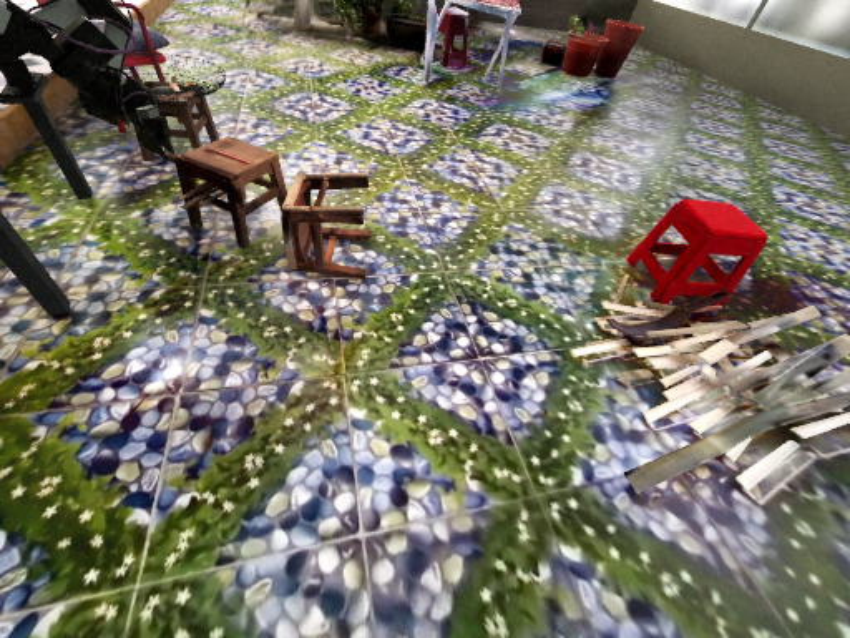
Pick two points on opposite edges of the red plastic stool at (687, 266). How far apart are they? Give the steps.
Physical span ≈ 42.3 cm
Opposite edges: (657, 302), (738, 208)
Span in pixels = √((738 − 657)² + (302 − 208)²) = 124 px
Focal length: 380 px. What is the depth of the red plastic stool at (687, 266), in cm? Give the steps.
Depth = focal length × physical span ÷ span in pixels = 380 × 42.3 ÷ 124 = 129.6 cm
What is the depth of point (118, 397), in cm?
90.3
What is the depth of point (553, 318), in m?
1.29
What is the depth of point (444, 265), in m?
1.41
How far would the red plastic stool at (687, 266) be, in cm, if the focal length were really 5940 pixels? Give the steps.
Depth = focal length × physical span ÷ span in pixels = 5940 × 42.3 ÷ 124 = 2026.3 cm
